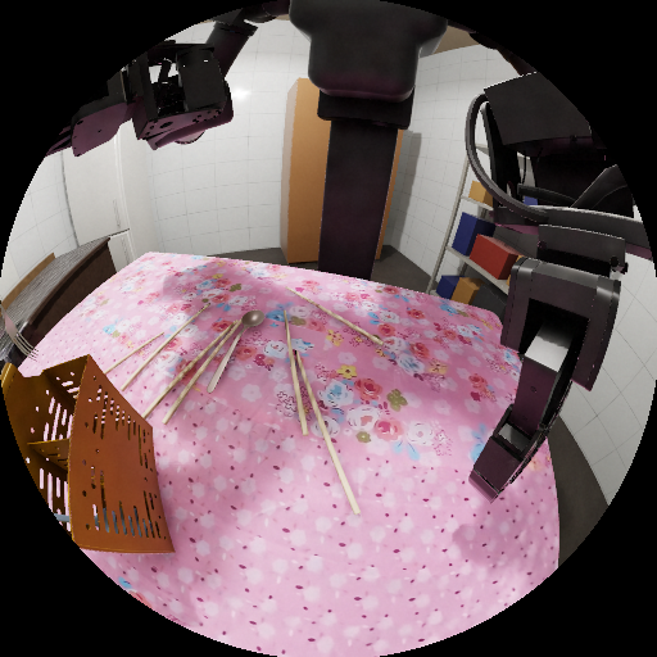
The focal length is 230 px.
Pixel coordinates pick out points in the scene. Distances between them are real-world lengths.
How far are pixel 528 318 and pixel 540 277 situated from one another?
2.0cm

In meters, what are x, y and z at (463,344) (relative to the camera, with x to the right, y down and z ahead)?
(0.249, 0.029, 0.369)

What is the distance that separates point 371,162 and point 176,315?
0.502 metres

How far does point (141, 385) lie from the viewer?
0.240m

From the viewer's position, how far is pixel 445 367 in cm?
32.4

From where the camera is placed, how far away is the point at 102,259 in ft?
2.930

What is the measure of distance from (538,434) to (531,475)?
25.2cm

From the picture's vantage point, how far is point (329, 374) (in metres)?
0.299

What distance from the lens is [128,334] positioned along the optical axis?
30.4 cm

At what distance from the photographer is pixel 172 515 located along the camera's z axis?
0.134m

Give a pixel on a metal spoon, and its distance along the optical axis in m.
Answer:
[254,316], 0.369 m

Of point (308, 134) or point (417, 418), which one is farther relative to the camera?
point (308, 134)

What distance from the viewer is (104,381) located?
13.0 centimetres

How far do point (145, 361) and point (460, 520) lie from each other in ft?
1.491

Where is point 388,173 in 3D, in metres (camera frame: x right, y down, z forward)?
(0.130, -0.337, 0.408)

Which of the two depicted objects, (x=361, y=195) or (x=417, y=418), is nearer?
(x=417, y=418)

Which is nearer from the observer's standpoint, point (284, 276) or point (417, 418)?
point (417, 418)

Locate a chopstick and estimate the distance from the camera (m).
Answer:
[175,381], 0.249 m

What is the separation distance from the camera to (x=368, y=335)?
35.4cm

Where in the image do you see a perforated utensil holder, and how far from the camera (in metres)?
(130, 485), 0.107 metres
